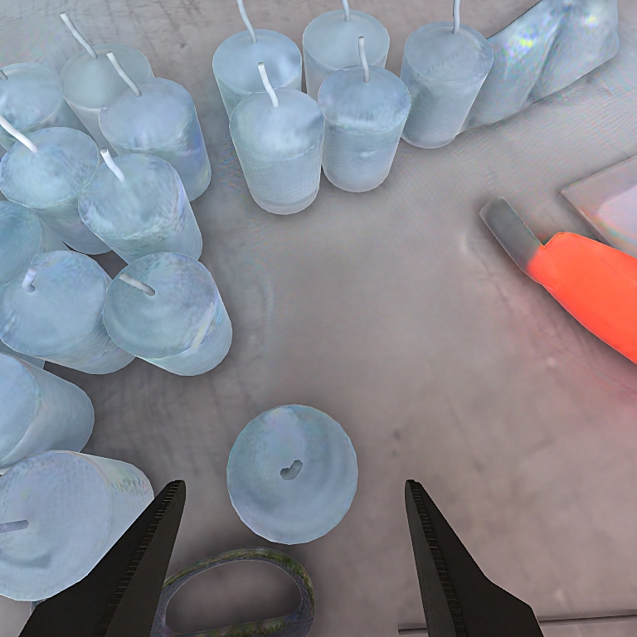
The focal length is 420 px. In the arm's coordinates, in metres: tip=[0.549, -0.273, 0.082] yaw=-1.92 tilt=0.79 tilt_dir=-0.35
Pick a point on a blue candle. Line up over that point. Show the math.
Blue candle: pixel (272, 469)
Going straight down, the gripper lands at: (296, 481)
Error right in the picture ≈ -0.007 m
Error up in the picture ≈ 0.003 m
Picture right, in the arm's axes = (cos(yaw), sin(yaw)) = (cos(-1.92), sin(-1.92)) = (-0.342, -0.940)
Picture up, in the arm's axes = (-sin(yaw), cos(yaw)) = (0.940, -0.342)
Move = error right × picture right + error up × picture up = -0.007 × (-0.342, -0.940) + 0.003 × (0.940, -0.342) = (0.005, 0.006) m
Target = tip + move = (0.549, -0.273) + (0.005, 0.006) = (0.554, -0.267) m
Length of the move = √(0.005² + 0.006²) = 0.008 m
Lined up to begin with (within 0.02 m)? 0.008 < 0.02, so yes
